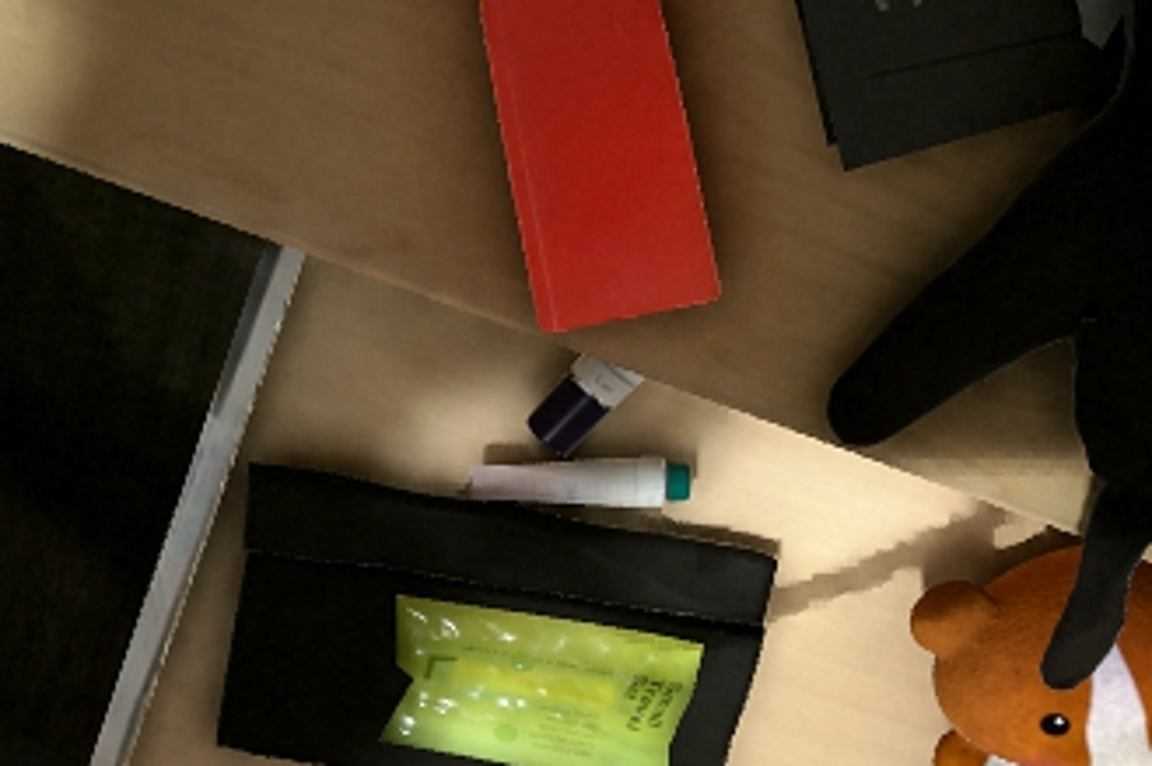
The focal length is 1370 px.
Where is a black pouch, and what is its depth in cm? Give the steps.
Pixel: (330, 683)
Opposite edges: (238, 605), (752, 688)
Span in pixels = √((752 - 238)² + (688 - 605)²) = 521 px
True span ≈ 16.9 cm
Depth = focal length × true span / span in pixels = 1370 × 16.9 / 521 = 44.4 cm
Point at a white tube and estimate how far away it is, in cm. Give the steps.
Pixel: (597, 477)
Opposite edges: (473, 482), (668, 482)
Span in pixels = 668 - 473 = 195 px
True span ≈ 6.1 cm
Depth = focal length × true span / span in pixels = 1370 × 6.1 / 195 = 42.9 cm
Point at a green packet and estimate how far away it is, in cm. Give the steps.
Pixel: (467, 704)
Opposite edges: (396, 659), (679, 723)
Span in pixels = √((679 - 396)² + (723 - 659)²) = 290 px
True span ≈ 9.6 cm
Depth = focal length × true span / span in pixels = 1370 × 9.6 / 290 = 45.4 cm
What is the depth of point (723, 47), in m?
0.308
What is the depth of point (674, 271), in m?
0.308
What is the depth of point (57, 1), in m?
0.297
